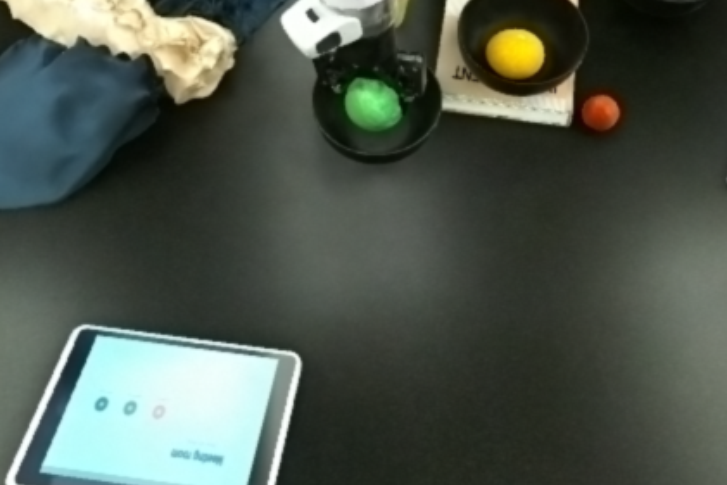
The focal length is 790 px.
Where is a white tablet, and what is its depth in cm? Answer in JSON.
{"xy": [106, 394], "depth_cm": 84.8}
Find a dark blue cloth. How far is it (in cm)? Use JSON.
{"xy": [47, 90], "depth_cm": 99.8}
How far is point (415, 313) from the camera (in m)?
0.953
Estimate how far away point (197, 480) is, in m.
0.794
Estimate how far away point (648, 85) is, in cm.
111.6
